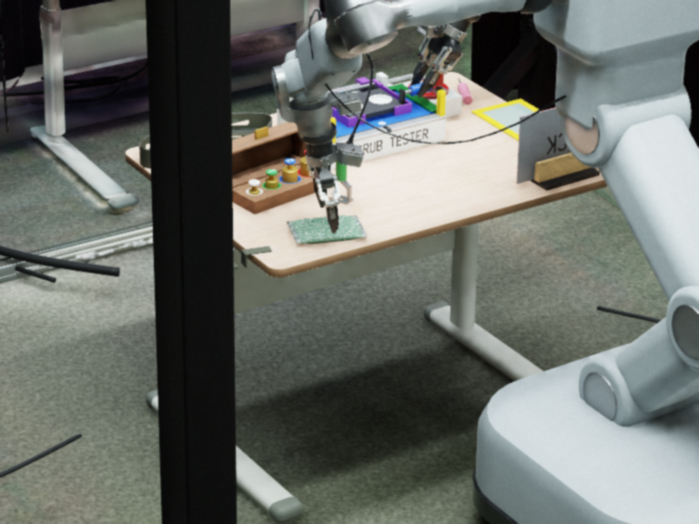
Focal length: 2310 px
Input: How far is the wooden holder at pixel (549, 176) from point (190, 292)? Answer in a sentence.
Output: A string stretched from the wooden holder at pixel (549, 176) to point (190, 292) would measure 1.60 m.
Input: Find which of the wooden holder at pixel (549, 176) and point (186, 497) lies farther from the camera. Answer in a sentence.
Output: As for the wooden holder at pixel (549, 176) and point (186, 497), the farther away is the wooden holder at pixel (549, 176).
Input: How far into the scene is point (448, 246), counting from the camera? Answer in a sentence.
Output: Seen from the camera, point (448, 246) lies at a depth of 4.99 m.
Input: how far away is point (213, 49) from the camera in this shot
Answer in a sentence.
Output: In this image, the depth of point (213, 49) is roughly 2.85 m.
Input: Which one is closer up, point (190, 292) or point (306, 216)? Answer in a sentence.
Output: Between point (190, 292) and point (306, 216), the one that comes first in depth is point (190, 292).
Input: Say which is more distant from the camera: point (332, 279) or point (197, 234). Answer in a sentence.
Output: Of the pair point (332, 279) and point (197, 234), the one farther out is point (332, 279).
